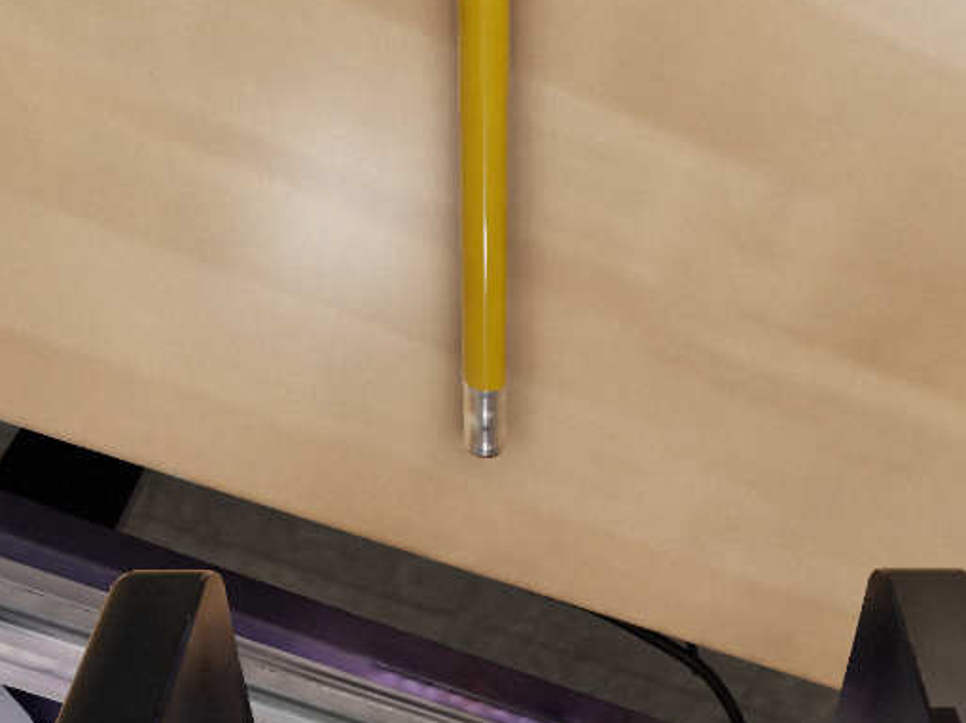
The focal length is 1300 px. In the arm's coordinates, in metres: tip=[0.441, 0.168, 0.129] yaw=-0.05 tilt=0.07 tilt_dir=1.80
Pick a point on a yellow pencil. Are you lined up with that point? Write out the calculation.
Yellow pencil: pixel (480, 36)
Spot straight below the gripper: (559, 56)
Error right in the picture ≈ -0.012 m
Error up in the picture ≈ 0.005 m
Picture right, in the arm's axes = (cos(yaw), sin(yaw)) = (cos(-0.05), sin(-0.05)) = (0.999, -0.050)
Picture up, in the arm's axes = (-sin(yaw), cos(yaw)) = (0.050, 0.999)
Move = error right × picture right + error up × picture up = -0.012 × (0.999, -0.050) + 0.005 × (0.050, 0.999) = (-0.012, 0.006) m
Goal = tip + move = (0.441, 0.168) + (-0.012, 0.006) = (0.429, 0.174) m
Distance to move = √((-0.012)² + 0.006²) = 0.013 m
Lined up (within 0.02 m)? 0.013 < 0.02, so yes
